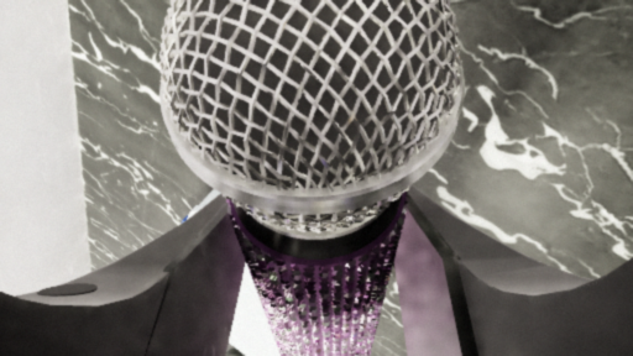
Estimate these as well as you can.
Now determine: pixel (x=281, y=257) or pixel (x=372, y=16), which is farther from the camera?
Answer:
Pixel (x=281, y=257)
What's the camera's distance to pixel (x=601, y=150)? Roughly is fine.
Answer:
24 centimetres
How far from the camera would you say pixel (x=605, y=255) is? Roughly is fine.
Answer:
28 centimetres
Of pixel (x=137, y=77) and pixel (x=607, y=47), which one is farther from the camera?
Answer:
Pixel (x=137, y=77)
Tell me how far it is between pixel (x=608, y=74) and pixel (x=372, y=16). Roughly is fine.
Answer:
19 centimetres
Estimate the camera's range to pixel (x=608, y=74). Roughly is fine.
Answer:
22 centimetres
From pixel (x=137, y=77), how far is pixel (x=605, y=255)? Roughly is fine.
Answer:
32 centimetres
